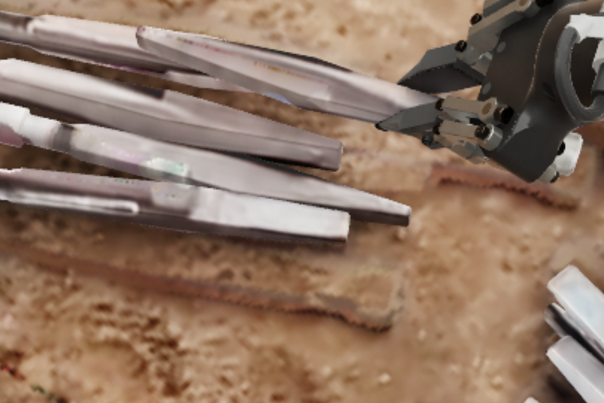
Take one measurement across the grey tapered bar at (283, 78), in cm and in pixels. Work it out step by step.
Actual size ~ 2.3 cm
Edges: (277, 99), (292, 53)
Apparent size = sqrt((292 - 277)**2 + (99 - 53)**2) = 48 px
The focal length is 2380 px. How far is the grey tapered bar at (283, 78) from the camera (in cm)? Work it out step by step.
Depth = focal length * actual size / apparent size = 2380 * 2.3 / 48 = 114.0 cm
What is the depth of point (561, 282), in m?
1.09
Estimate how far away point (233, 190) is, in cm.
114.3
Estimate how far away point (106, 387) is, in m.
1.14
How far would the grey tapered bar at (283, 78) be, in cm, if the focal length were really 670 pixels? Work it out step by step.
Depth = focal length * actual size / apparent size = 670 * 2.3 / 48 = 32.1 cm
